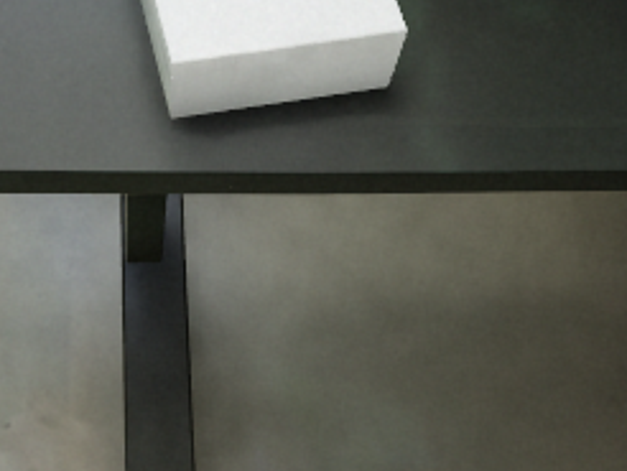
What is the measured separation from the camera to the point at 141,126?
0.40 m

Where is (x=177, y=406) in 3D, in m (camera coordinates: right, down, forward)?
(-0.138, 0.173, 1.062)

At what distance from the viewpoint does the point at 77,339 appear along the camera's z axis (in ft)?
3.74

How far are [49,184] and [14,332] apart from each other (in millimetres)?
782

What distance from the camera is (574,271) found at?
4.153 ft

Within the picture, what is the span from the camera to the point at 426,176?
0.41m

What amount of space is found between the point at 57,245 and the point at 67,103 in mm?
808

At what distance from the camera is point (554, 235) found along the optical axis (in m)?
1.28

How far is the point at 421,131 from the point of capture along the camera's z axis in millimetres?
419

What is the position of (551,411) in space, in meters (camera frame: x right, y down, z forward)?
(0.267, 0.197, 1.190)

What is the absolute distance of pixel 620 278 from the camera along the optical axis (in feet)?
4.17

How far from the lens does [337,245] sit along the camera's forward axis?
48.50 inches

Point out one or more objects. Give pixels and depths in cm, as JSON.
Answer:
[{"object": "white box", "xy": [238, 82], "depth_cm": 39.0}]
